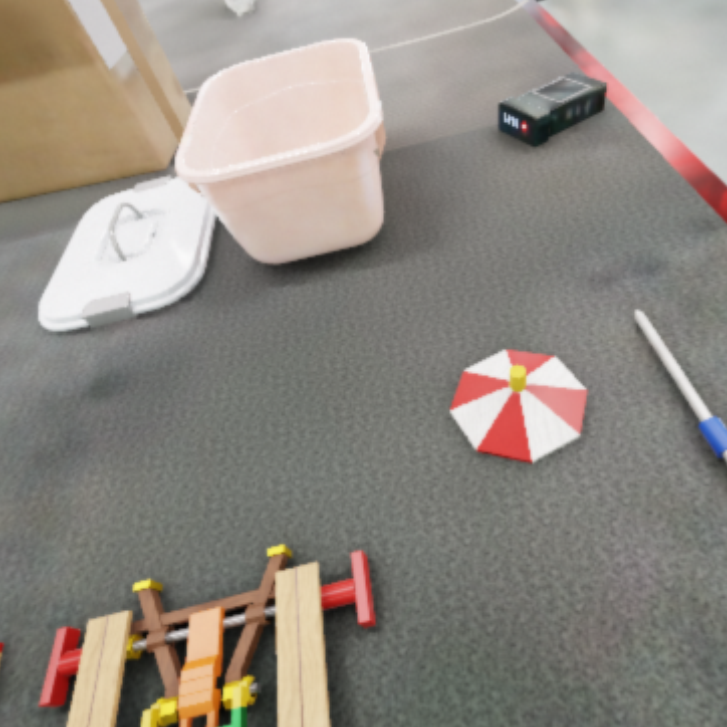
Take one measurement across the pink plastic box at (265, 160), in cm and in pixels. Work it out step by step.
Actual span ≈ 21.4 cm
Edges: (185, 180), (385, 132)
Apparent span = sqrt((385 - 185)^2 + (180 - 132)^2) = 206 px
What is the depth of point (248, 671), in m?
0.330
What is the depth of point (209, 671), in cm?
31.4
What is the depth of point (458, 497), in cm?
38.0
